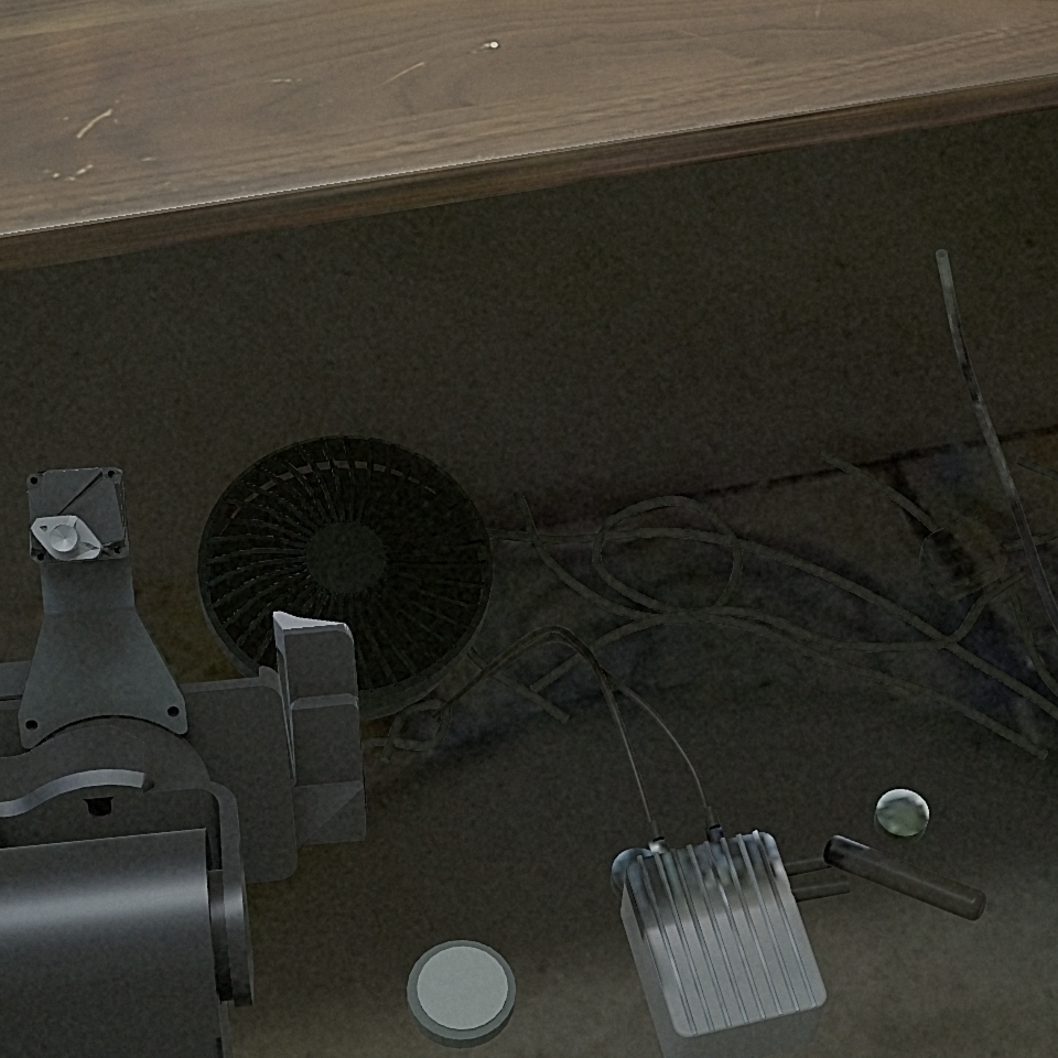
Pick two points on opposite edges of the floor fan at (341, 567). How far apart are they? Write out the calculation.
Physical span ≈ 20.9 cm
Edges: (208, 517), (483, 621)
Span in the image = √((483 - 208)² + (621 - 517)²) = 294 px
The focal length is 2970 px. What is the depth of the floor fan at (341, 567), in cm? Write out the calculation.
Distance = focal length · physical span / span in the image = 2970 · 20.9 / 294 = 211.1 cm
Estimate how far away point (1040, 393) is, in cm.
232.6
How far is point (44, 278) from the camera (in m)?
2.32
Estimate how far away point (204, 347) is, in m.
2.29
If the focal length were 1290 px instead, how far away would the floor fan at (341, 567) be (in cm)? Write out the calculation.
Distance = focal length · physical span / span in the image = 1290 · 20.9 / 294 = 91.7 cm
